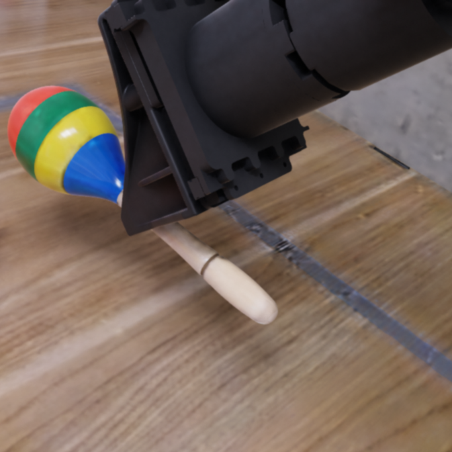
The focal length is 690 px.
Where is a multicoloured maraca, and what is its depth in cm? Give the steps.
Pixel: (65, 138)
Endpoints: (7, 126), (122, 154)
Apparent span = sqrt((122 - 7)**2 + (154 - 126)**2) = 118 px
Physical span ~ 6.8 cm
Depth = focal length * physical span / apparent span = 690 * 6.8 / 118 = 39.8 cm
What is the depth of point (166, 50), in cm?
28.7
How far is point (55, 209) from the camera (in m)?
0.513
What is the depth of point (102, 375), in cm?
40.3
